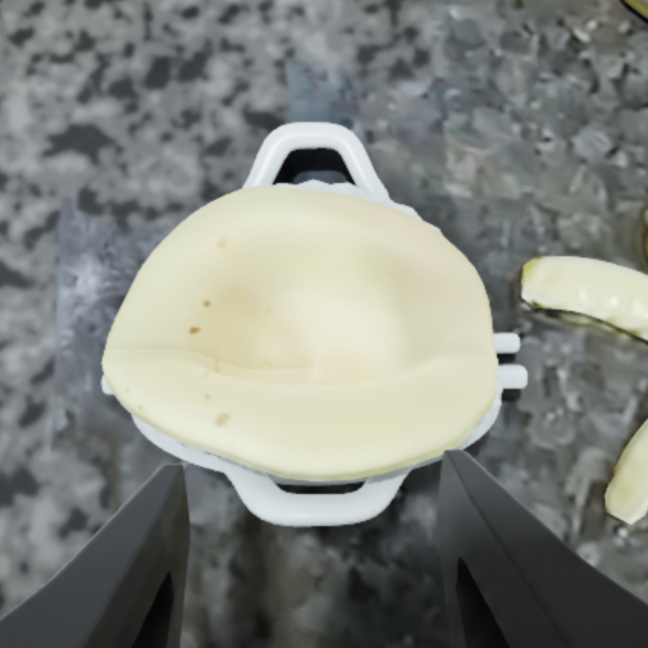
How wide should I open the fingers to get around the yellow dough round seen at <397, 334> (centimetres)? A rough figure will do. Number only.

8

How far back from the lens is the yellow dough round seen at <397, 334> (centimetres)? A rough figure will do. Number only.

17

